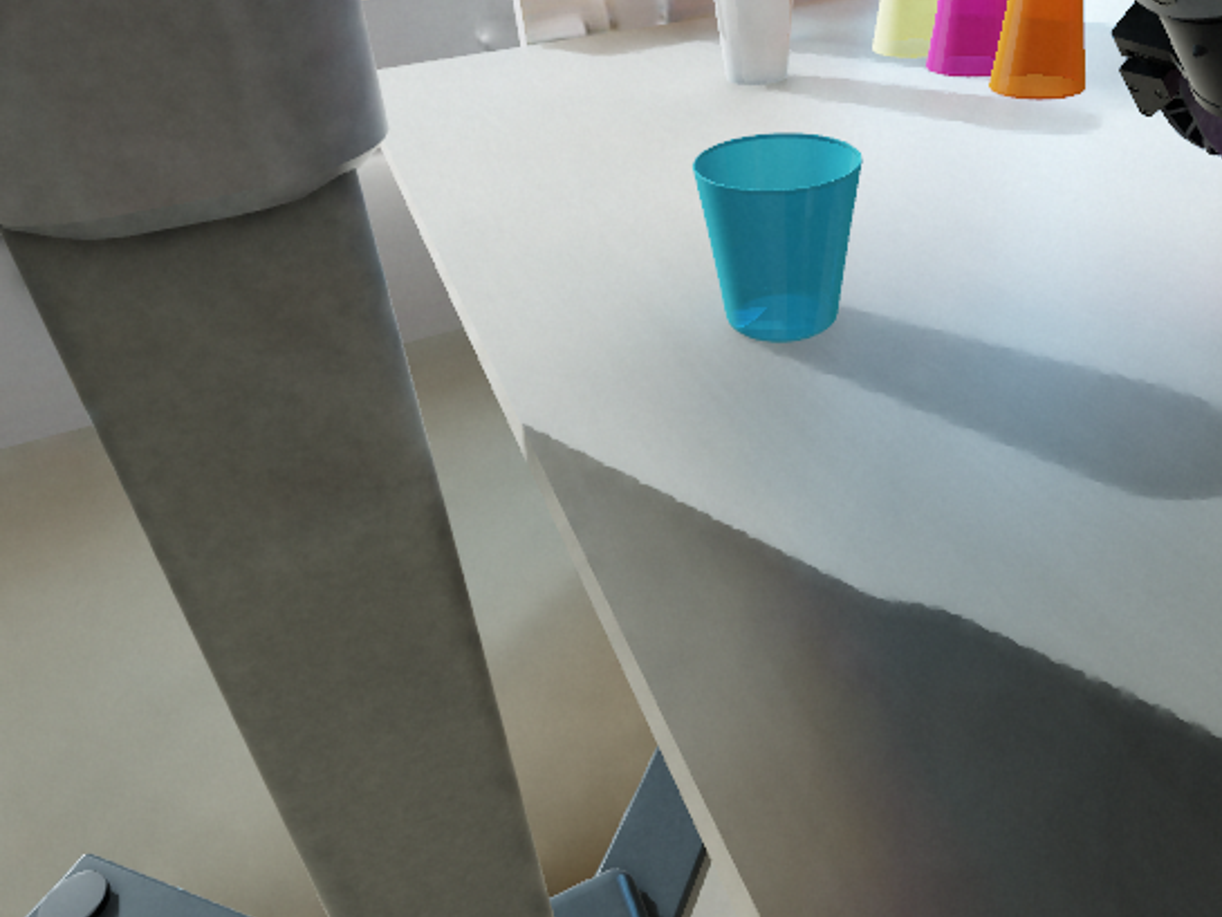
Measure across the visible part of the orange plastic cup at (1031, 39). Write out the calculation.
Physical size ≈ 6.4 cm
Opposite edges: (1000, 39), (1084, 39)
Apparent size = 1084 - 1000 = 84 px
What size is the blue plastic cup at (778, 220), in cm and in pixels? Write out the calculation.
Physical size ≈ 10.4 cm
Opposite edges: (778, 132), (778, 342)
Apparent size = 342 - 132 = 210 px
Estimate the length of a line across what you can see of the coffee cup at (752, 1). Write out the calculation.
Physical size ≈ 6.7 cm
Opposite edges: (715, 1), (793, 1)
Apparent size = 793 - 715 = 78 px
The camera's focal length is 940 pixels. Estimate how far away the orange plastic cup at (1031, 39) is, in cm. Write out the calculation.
Distance = focal length · physical size / apparent size = 940 · 6.4 / 84 = 71.6 cm
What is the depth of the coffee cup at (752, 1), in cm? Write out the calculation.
Distance = focal length · physical size / apparent size = 940 · 6.7 / 78 = 80.7 cm
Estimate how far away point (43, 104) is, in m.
0.241
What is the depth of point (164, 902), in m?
0.853
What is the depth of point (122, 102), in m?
0.248
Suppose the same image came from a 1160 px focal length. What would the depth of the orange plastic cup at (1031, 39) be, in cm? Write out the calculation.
Distance = focal length · physical size / apparent size = 1160 · 6.4 / 84 = 88.4 cm
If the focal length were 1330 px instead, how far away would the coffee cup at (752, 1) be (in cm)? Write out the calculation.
Distance = focal length · physical size / apparent size = 1330 · 6.7 / 78 = 114.2 cm
